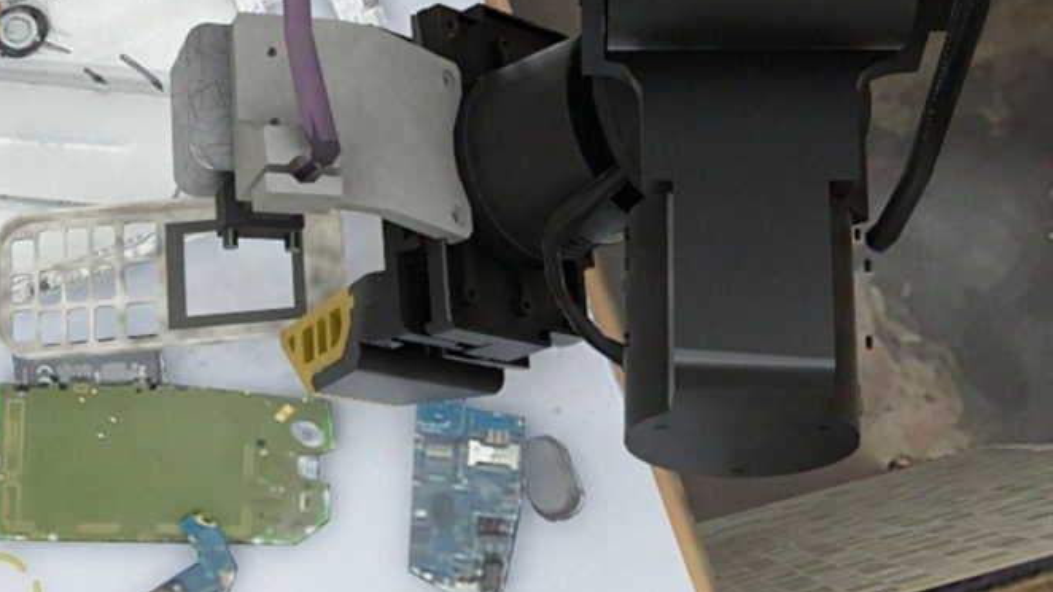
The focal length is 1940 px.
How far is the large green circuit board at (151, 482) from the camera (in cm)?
67.9
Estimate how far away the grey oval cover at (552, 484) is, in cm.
66.8
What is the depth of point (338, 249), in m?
0.627
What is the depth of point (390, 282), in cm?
53.6
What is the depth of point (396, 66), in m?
0.524
